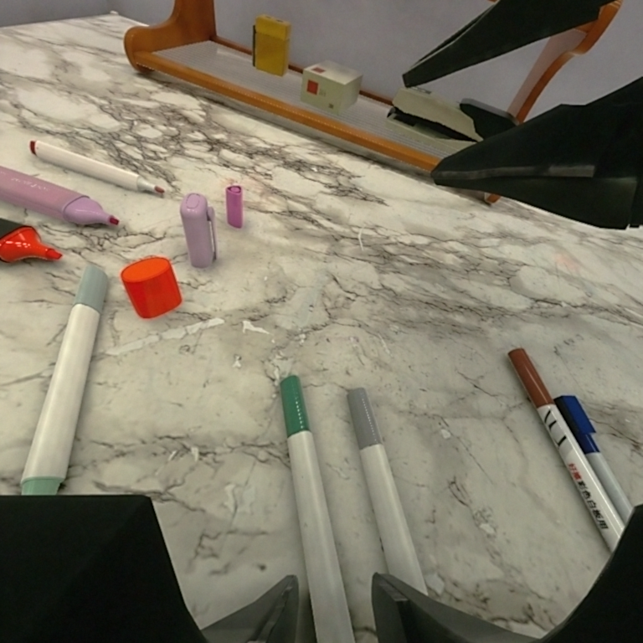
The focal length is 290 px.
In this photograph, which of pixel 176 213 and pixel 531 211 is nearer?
pixel 176 213

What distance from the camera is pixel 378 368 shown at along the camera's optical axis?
0.186m

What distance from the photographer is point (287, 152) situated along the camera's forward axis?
0.337m

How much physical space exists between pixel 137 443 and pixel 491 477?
0.181m

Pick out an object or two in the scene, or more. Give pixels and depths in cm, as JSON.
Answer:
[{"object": "small white box", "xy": [336, 98], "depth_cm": 36.9}, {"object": "pink highlighter pen", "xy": [38, 189], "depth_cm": 20.1}, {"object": "green capped white pen", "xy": [308, 507], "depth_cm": 12.5}]

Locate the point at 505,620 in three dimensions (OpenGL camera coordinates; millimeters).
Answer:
(77, -126, -124)

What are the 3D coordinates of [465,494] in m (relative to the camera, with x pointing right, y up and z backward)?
(0.074, -0.089, -0.151)

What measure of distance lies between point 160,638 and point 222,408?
13.7 cm

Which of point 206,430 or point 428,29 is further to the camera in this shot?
point 428,29

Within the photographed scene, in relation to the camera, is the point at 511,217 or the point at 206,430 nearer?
the point at 206,430

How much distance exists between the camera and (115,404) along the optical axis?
144 millimetres

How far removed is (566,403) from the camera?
0.182m

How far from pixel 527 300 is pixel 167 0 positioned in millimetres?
763

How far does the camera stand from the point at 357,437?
0.153 meters

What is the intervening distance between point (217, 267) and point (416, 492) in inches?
7.31

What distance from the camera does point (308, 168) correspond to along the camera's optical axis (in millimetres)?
324

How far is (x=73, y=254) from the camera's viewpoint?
193mm

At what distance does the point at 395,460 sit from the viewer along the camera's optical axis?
0.507 ft
